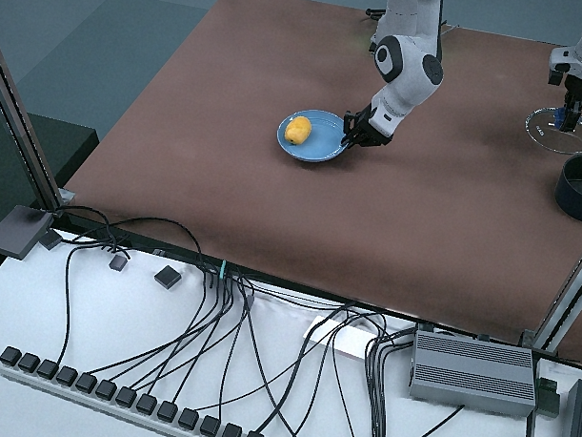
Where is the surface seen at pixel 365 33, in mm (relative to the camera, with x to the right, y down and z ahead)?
(254, -629, 2051)

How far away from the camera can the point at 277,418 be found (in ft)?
3.83

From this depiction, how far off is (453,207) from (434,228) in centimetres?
9.1

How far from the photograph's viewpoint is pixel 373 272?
1.39 m

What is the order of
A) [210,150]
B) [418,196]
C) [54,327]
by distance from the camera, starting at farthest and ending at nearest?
1. [210,150]
2. [418,196]
3. [54,327]

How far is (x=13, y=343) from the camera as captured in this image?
1275mm

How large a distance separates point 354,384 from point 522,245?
55.3cm

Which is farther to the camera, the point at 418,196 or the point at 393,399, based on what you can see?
the point at 418,196

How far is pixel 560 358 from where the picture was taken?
123.3 cm

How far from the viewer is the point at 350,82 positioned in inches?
73.61

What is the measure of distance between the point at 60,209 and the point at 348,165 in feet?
2.47

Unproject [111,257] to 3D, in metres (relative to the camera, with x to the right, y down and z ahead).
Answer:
(-0.427, 0.092, 1.426)

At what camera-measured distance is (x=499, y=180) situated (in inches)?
62.50

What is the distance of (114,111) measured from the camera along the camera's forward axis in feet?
9.68

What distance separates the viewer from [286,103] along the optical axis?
1801 millimetres

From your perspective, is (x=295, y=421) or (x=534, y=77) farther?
(x=534, y=77)

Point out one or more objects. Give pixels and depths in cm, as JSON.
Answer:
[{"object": "yellow potato", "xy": [294, 131], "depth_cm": 160.9}]

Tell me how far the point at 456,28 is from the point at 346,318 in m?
1.24
